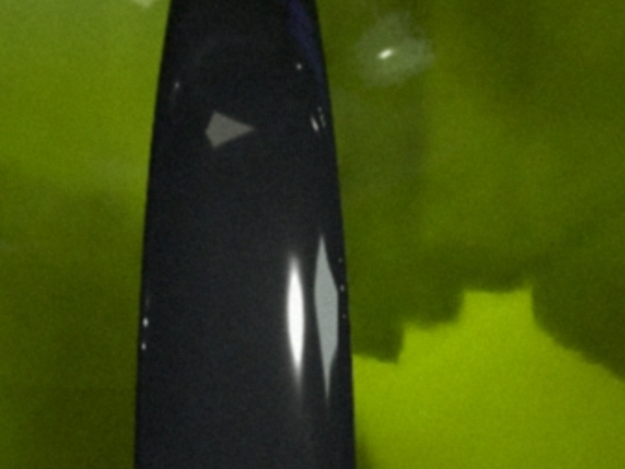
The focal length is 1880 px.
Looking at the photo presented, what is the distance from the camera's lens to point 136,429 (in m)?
0.170

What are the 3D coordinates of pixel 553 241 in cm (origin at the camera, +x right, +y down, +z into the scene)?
(2.6, 0.1, 21.1)

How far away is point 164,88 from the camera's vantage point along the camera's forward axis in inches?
6.53

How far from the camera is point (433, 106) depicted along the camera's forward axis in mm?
221

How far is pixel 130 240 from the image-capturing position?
22.2 cm

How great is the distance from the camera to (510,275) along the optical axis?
0.211 meters

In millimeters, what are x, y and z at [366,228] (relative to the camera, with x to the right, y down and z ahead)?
(6, -1, 219)

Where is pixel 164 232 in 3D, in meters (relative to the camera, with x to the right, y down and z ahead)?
(-0.013, 0.000, 0.166)

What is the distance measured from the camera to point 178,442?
16.9 centimetres

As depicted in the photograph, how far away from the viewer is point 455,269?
0.703 ft

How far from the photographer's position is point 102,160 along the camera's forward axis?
224mm

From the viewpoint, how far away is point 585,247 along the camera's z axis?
208mm
